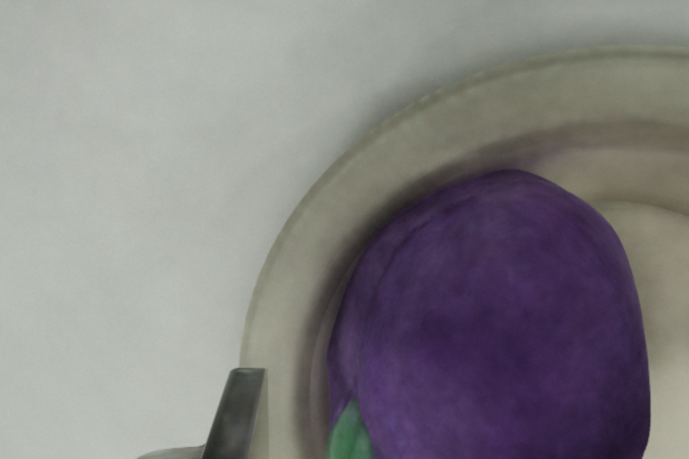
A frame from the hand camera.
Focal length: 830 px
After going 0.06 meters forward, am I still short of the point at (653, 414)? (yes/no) No
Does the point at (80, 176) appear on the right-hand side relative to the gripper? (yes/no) No
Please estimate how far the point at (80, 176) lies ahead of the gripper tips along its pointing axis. Around 0.072 meters to go.
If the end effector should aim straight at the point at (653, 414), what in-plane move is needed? The offset is 0.047 meters to the right and 0.020 meters down.
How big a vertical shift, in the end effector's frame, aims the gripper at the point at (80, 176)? That's 0.028 meters up, gripper frame.
